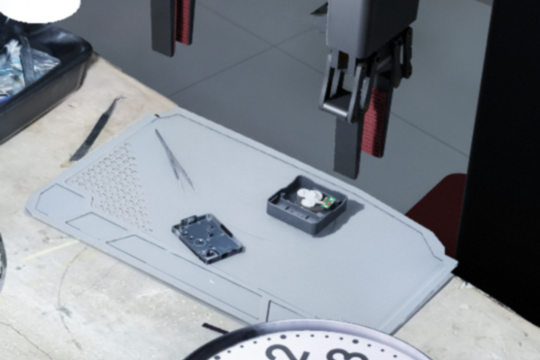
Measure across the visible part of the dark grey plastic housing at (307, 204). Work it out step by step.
Real size ≈ 5.9 cm
Endpoints: (277, 190), (335, 218)
Apparent size = √((335 − 277)² + (218 − 190)²) = 64 px
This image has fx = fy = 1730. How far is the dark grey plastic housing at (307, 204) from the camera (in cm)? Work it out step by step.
Distance = focal length × real size ÷ apparent size = 1730 × 5.9 ÷ 64 = 159.5 cm
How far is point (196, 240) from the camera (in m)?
1.537
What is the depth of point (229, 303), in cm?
147.5
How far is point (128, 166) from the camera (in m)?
1.623
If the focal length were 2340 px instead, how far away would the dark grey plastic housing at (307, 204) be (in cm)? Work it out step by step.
Distance = focal length × real size ÷ apparent size = 2340 × 5.9 ÷ 64 = 215.7 cm
